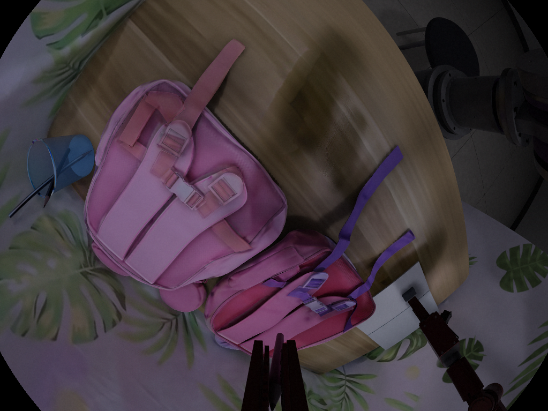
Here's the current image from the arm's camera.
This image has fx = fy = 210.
**The surface at (375, 363) to the black pen at (44, 183), how far?**
94.5 cm.

**Distance of the black pen at (44, 183) from the lens?**
19.0 cm.

**From this vantage point, how far off is the pink backpack strap at (209, 82)?**
23.2 cm.

